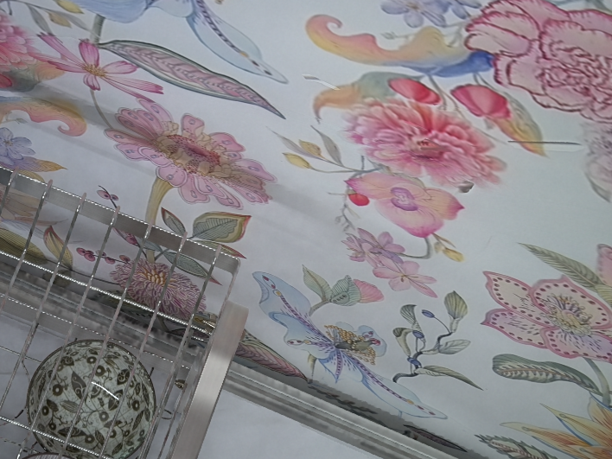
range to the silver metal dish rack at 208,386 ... 1.99 meters.
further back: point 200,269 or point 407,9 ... Point 200,269.
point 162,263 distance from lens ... 2.40 meters.
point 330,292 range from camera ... 2.34 meters.
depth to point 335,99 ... 2.04 meters.
